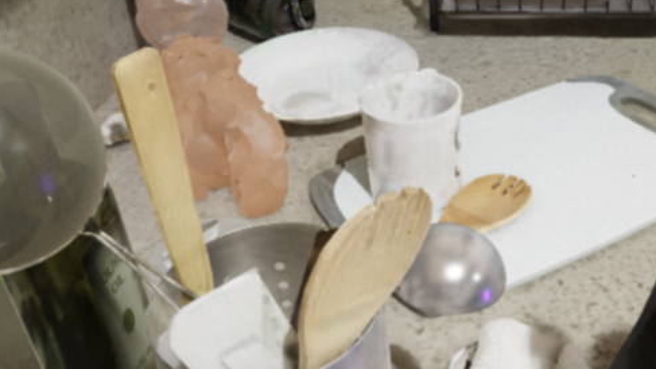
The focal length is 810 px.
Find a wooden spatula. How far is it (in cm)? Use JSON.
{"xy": [146, 104], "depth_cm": 37.7}
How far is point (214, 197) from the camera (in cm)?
79.6
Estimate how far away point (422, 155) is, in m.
0.693
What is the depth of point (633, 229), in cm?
68.7
